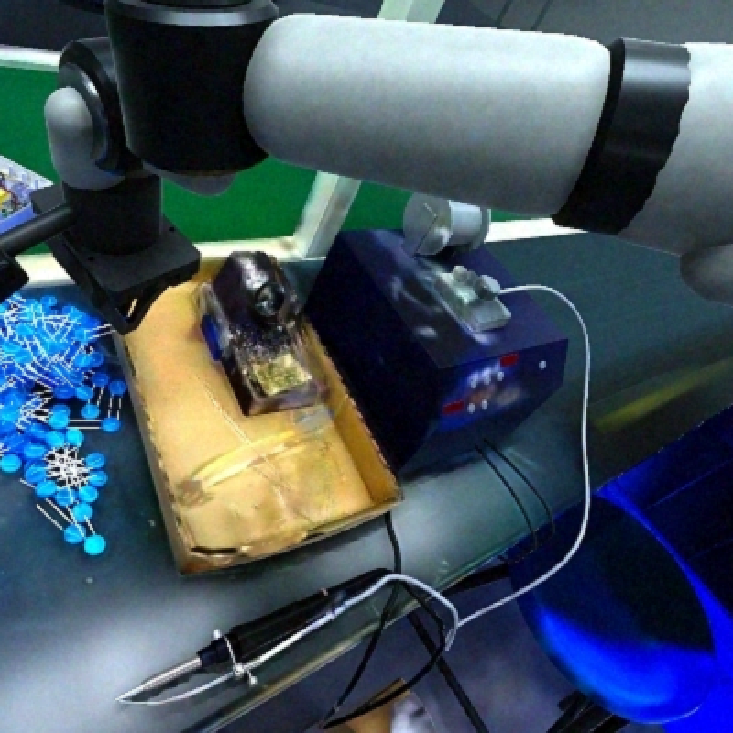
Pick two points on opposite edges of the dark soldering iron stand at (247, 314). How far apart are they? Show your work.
Real size ≈ 15.2 cm
Endpoints: (225, 261), (287, 410)
Apparent size = √((287 - 225)² + (410 - 261)²) = 161 px
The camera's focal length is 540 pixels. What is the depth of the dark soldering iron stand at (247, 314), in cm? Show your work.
Depth = focal length · real size / apparent size = 540 · 15.2 / 161 = 51.0 cm
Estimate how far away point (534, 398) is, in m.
0.512
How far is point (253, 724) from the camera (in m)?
0.965
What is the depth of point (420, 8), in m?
0.472
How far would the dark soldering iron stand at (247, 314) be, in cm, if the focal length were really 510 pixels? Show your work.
Depth = focal length · real size / apparent size = 510 · 15.2 / 161 = 48.1 cm
